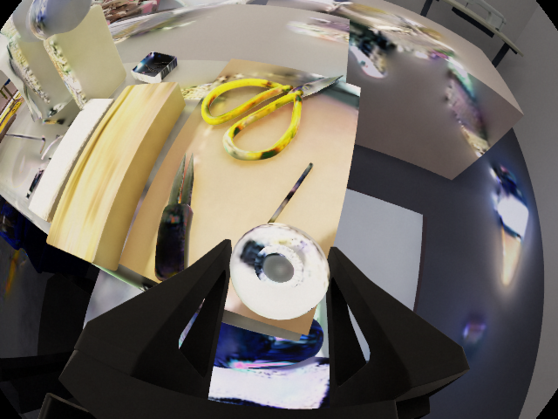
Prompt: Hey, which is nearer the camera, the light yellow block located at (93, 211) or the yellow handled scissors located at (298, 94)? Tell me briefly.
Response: The light yellow block is in front.

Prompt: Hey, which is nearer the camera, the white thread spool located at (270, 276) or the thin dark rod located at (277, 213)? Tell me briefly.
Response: The white thread spool is in front.

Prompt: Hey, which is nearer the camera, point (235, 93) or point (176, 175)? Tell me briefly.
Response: Point (176, 175) is in front.

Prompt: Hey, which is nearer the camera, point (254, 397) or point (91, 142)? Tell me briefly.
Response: Point (91, 142) is in front.

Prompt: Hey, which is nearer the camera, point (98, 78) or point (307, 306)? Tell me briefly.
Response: Point (307, 306) is in front.

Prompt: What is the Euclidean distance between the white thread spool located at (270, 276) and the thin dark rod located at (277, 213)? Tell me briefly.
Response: That's roughly 7.9 cm.

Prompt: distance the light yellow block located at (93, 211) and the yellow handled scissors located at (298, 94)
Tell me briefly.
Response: About 21.2 cm apart.

